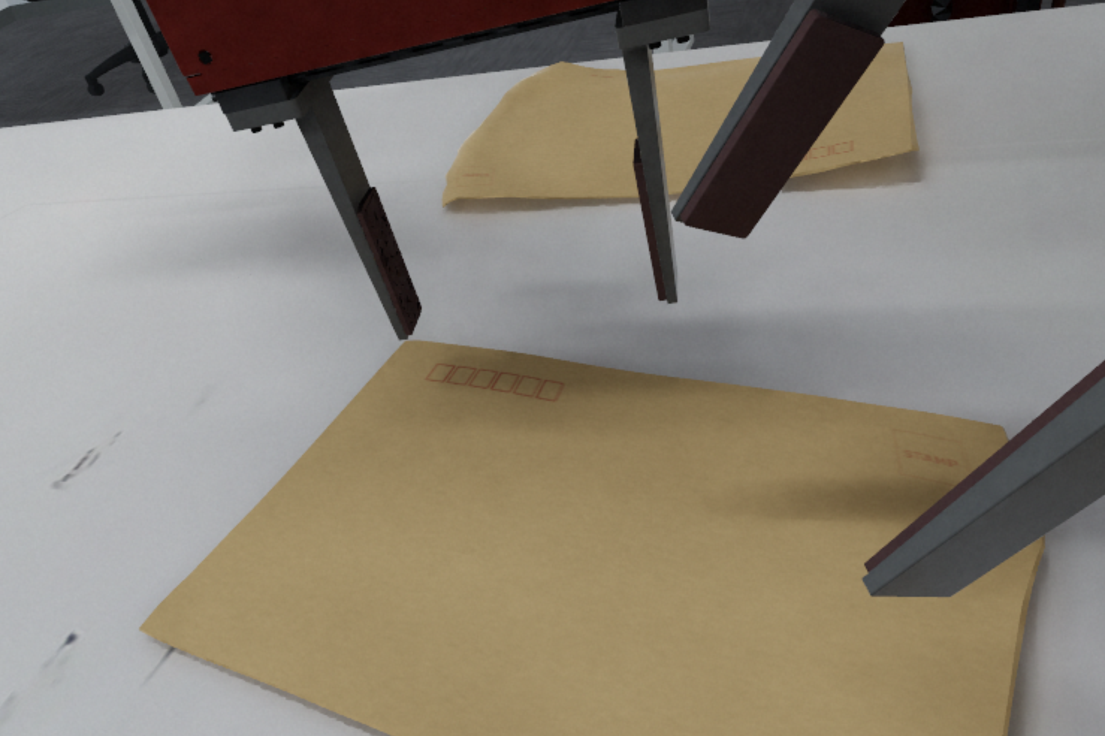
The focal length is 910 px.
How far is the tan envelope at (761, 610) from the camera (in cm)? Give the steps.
Physical size ≈ 23.9 cm
Endpoints: (308, 449), (1012, 699)
Size in pixels = √((1012 − 308)² + (699 − 449)²) = 747 px
Distance = focal length × physical size / size in pixels = 910 × 23.9 / 747 = 29.1 cm
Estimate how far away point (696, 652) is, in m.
0.241
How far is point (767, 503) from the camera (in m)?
0.275
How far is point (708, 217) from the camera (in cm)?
21.8
